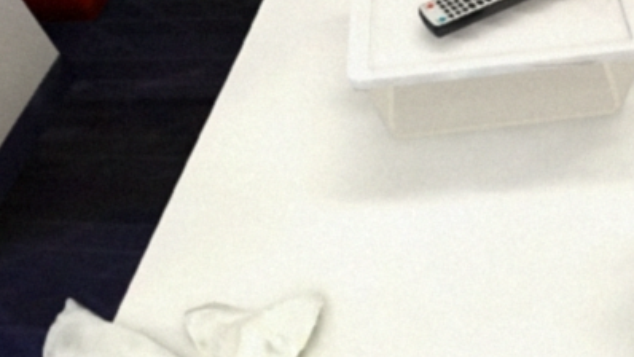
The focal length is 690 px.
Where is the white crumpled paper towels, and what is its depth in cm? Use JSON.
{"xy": [270, 335], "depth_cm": 67.6}
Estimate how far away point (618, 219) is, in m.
0.726
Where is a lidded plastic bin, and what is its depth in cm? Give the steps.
Location: (574, 91)
Endpoints: (377, 113), (632, 82)
Span in pixels = sqrt((632 - 377)**2 + (113 - 82)**2) = 257 px
Actual span ~ 28.7 cm
Depth = focal length * actual span / span in pixels = 690 * 28.7 / 257 = 77.1 cm
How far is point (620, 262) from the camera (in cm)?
69.4
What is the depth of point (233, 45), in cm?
223.3
